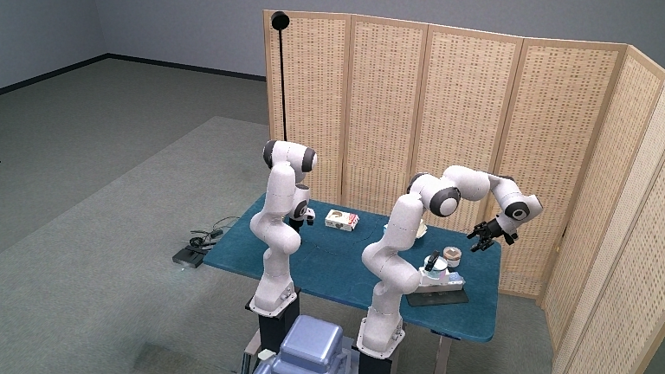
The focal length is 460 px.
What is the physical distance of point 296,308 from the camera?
7.022 ft

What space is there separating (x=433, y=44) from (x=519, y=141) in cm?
72.1

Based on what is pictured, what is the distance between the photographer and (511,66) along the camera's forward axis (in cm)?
234.7

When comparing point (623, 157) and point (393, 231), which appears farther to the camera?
point (623, 157)

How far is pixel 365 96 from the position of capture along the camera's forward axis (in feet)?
9.384

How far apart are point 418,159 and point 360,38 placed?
824mm

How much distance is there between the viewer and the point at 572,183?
2594 mm

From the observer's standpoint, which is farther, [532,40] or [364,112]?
[364,112]

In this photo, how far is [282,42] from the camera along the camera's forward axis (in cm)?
278.7

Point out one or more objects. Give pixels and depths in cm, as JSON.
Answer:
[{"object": "black box", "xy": [187, 255], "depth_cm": 335.0}, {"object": "light stand", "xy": [283, 22], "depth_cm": 261.3}]

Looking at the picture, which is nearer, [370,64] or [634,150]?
[634,150]

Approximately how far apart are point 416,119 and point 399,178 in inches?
17.30

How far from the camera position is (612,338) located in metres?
1.544

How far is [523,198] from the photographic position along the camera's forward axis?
5.824 feet

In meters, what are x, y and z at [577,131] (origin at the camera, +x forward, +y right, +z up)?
(2.444, 1.311, 0.299)

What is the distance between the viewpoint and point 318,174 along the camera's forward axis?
324.8 cm

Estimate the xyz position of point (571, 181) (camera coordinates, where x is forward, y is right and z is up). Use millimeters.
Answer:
(2588, 1359, 32)

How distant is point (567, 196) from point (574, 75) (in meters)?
0.712
